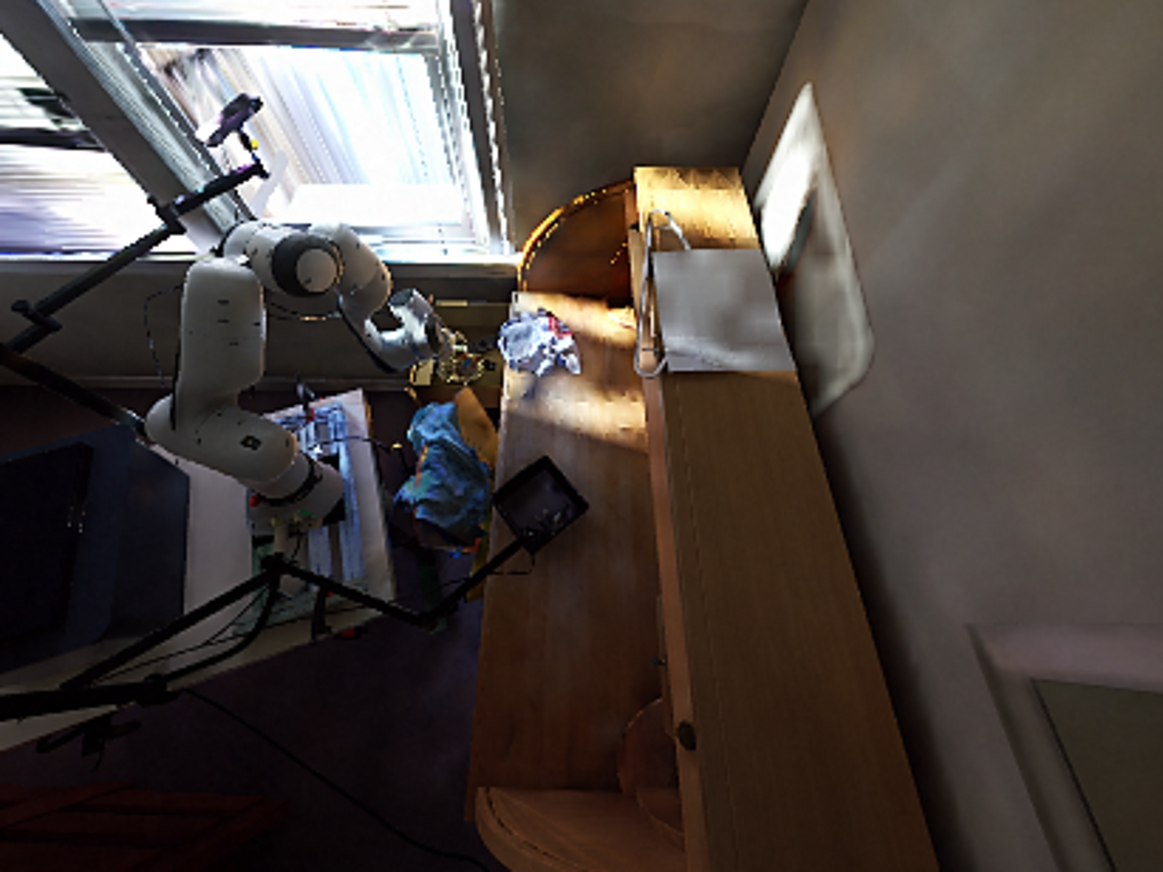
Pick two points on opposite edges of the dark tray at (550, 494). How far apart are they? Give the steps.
Physical size ~ 17.8 cm
Opposite edges: (509, 527), (567, 478)
Size in the image = sqrt((567 - 509)**2 + (527 - 478)**2) = 76 px
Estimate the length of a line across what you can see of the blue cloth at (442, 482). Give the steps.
Physical size ~ 32.7 cm
Opposite edges: (438, 532), (450, 402)
Size in the image = sqrt((450 - 438)**2 + (532 - 402)**2) = 131 px
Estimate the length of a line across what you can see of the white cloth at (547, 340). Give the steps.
Physical size ~ 21.8 cm
Opposite edges: (500, 345), (574, 338)
Size in the image = sqrt((574 - 500)**2 + (345 - 338)**2) = 74 px
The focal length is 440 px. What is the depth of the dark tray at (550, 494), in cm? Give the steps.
Distance = focal length * physical size / size in the image = 440 * 17.8 / 76 = 103.1 cm
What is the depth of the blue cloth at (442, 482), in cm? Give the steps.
Distance = focal length * physical size / size in the image = 440 * 32.7 / 131 = 109.8 cm
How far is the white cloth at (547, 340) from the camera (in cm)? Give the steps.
Distance = focal length * physical size / size in the image = 440 * 21.8 / 74 = 129.6 cm
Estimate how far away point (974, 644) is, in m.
0.442
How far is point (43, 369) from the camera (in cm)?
87.2
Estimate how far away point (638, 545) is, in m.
1.011
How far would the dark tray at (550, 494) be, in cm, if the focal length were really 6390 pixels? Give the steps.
Distance = focal length * physical size / size in the image = 6390 * 17.8 / 76 = 1496.6 cm
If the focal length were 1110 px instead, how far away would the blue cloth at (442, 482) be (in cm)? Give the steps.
Distance = focal length * physical size / size in the image = 1110 * 32.7 / 131 = 277.1 cm
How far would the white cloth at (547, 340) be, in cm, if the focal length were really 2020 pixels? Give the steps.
Distance = focal length * physical size / size in the image = 2020 * 21.8 / 74 = 595.1 cm
